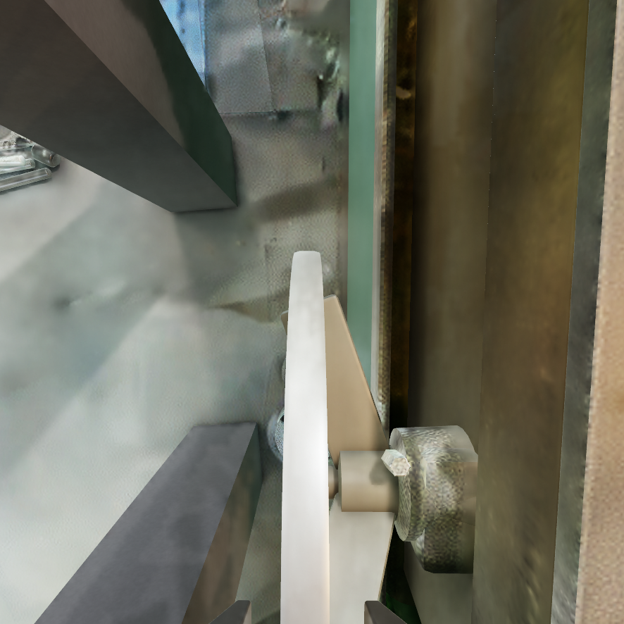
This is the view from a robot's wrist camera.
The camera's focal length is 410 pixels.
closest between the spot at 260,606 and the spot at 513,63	spot at 513,63
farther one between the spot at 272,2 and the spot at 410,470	spot at 272,2
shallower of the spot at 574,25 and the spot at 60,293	spot at 574,25
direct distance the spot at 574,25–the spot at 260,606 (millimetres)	1121
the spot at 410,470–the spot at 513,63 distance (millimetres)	196
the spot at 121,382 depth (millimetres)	892
